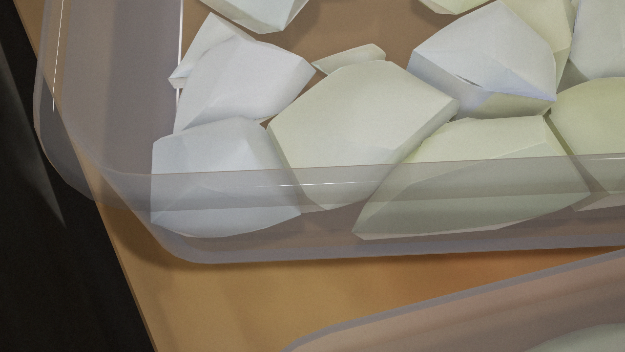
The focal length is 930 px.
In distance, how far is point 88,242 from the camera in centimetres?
30.0

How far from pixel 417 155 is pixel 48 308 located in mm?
88

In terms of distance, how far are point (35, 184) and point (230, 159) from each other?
6.3 cm

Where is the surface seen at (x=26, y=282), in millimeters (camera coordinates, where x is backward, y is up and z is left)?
(-183, -21, 56)

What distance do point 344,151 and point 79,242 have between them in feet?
0.351

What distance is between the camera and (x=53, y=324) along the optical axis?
0.192 meters

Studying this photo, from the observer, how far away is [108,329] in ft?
0.861

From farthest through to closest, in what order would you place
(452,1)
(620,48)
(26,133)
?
(26,133)
(452,1)
(620,48)

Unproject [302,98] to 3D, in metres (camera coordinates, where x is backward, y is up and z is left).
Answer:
(-0.228, 0.019, 0.002)

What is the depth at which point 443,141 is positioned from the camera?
0.710 feet

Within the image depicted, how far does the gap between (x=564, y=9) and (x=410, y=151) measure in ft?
0.193

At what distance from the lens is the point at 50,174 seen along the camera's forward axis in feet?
0.919

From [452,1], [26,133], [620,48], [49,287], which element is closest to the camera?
[49,287]

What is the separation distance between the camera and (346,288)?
22.8 cm

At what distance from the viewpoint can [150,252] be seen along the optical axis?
0.234m

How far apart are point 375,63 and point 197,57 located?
0.163ft

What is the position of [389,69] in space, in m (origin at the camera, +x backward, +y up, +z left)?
(-0.228, 0.026, -0.019)

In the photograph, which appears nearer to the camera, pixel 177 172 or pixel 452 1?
pixel 177 172

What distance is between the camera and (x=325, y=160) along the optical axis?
21.3cm

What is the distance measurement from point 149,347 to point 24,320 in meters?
0.177

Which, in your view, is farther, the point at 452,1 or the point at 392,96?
the point at 452,1

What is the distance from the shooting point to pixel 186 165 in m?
0.216

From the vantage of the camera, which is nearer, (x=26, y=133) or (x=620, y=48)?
(x=620, y=48)
